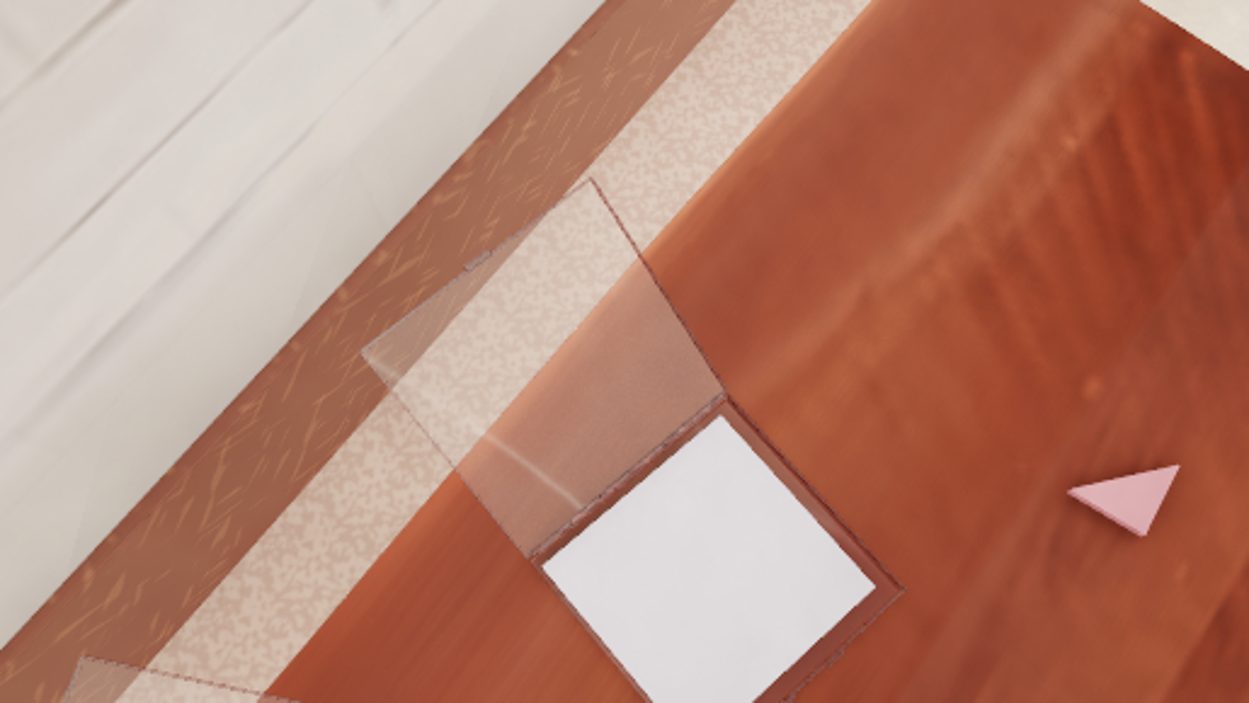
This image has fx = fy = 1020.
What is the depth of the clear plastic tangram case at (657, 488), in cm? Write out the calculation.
Real size ≈ 22.4 cm
Edges: (471, 259), (811, 678)
Apparent size = √((811 - 471)² + (678 - 259)²) = 540 px
Distance = focal length × real size / apparent size = 1020 × 22.4 / 540 = 42.3 cm
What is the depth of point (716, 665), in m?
0.428
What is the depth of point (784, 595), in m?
0.437
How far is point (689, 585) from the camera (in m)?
0.436
